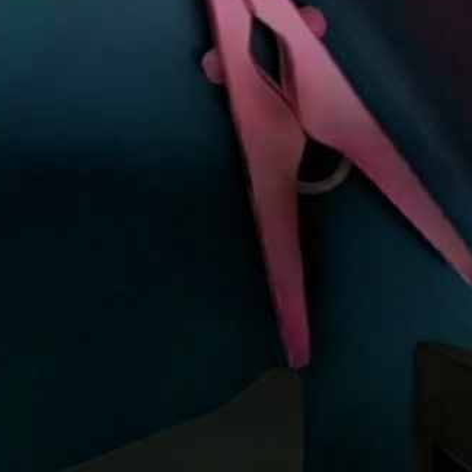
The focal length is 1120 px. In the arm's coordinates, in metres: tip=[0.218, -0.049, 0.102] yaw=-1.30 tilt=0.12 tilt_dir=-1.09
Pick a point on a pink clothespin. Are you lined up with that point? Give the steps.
Pink clothespin: pixel (309, 76)
Going straight down, the gripper lands at: (305, 302)
Offset right in the picture: about -0.002 m
Offset up in the picture: about 0.036 m
Picture right, in the arm's axes = (cos(yaw), sin(yaw)) = (cos(-1.30), sin(-1.30)) = (0.267, -0.964)
Picture up, in the arm's axes = (-sin(yaw), cos(yaw)) = (0.964, 0.267)
Move = offset right * picture right + offset up * picture up = -0.002 * (0.267, -0.964) + 0.036 * (0.964, 0.267) = (0.034, 0.012) m
Target = tip + move = (0.218, -0.049) + (0.034, 0.012) = (0.252, -0.037) m
Distance to move = sqrt(0.034^2 + 0.012^2) = 0.036 m
Lined up (within 0.02 m)? 0.036 >= 0.02, so no
